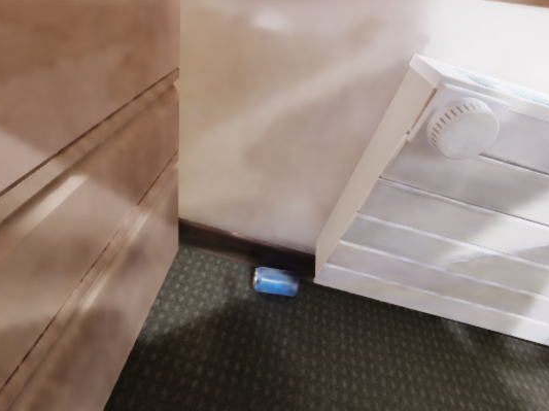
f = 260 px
So how long's the blue can at (261, 280)?
A. 25.6 centimetres
B. 18.1 centimetres
C. 9.1 centimetres
D. 12.8 centimetres
Answer: D
How far is the drawer at (101, 338) away from the blue can at (261, 280)?
A. 39.4 centimetres
B. 64.9 centimetres
C. 24.0 centimetres
D. 106.9 centimetres
Answer: A
The blue can at (261, 280) — how wide is it in reality?
A. 6.4 centimetres
B. 3.2 centimetres
Answer: A
